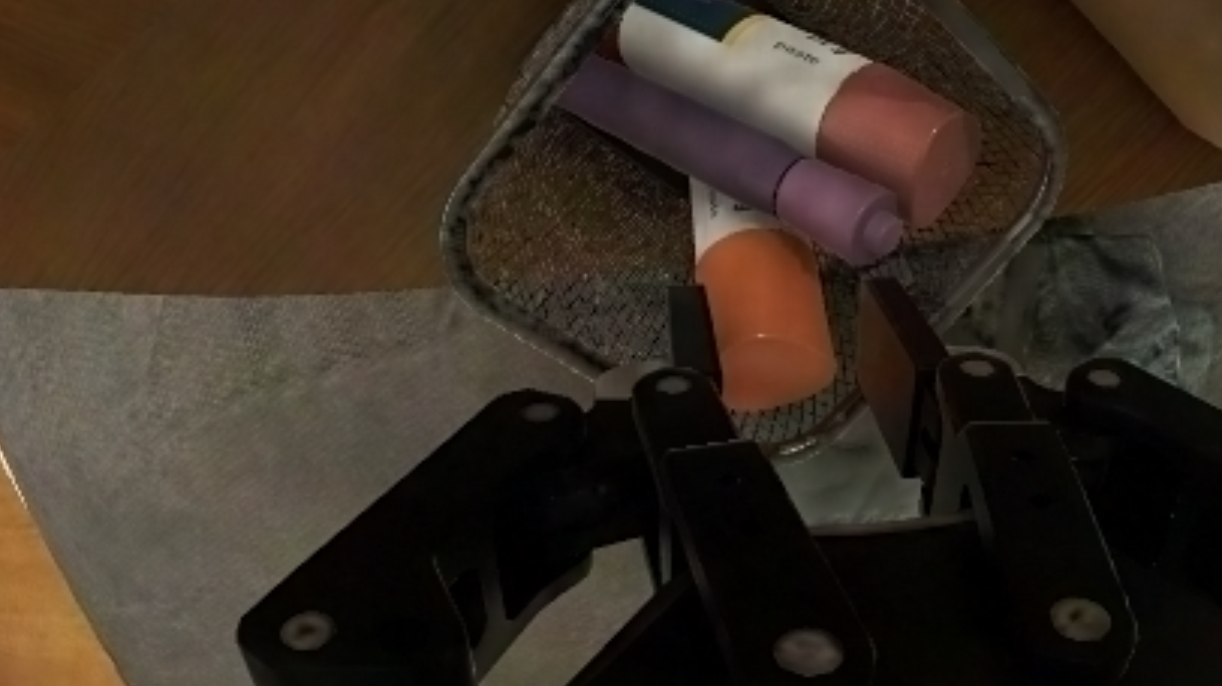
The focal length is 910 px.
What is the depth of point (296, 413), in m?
0.799
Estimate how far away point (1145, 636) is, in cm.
7.2
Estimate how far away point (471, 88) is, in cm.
25.5
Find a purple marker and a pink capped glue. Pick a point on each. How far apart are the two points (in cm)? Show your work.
Purple marker: at (696, 124), depth ≈ 20.1 cm
Pink capped glue: at (756, 64), depth ≈ 19.6 cm
Gap across the image ≈ 1.8 cm
Depth gap = 20.1 - 19.6 = 0.5 cm
Straight-line distance = sqrt(gap across the image^2 + depth gap^2) = sqrt(1.8^2 + 0.5^2) = 1.9 cm
